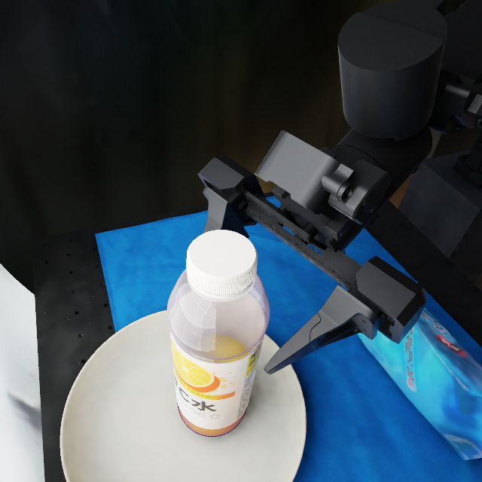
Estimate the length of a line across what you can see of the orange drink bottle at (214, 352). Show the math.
True size: about 5.9 cm
Edge pixels: (171, 350), (258, 356)
Size in pixels = sqrt((258 - 171)^2 + (356 - 350)^2) = 87 px
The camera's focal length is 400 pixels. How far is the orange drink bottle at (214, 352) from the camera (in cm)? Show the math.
Distance = focal length * true size / size in pixels = 400 * 5.9 / 87 = 27.1 cm
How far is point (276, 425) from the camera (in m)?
0.348
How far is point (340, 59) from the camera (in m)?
0.230
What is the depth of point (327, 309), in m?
0.248
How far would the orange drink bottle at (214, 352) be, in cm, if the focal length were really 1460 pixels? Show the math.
Distance = focal length * true size / size in pixels = 1460 * 5.9 / 87 = 99.0 cm
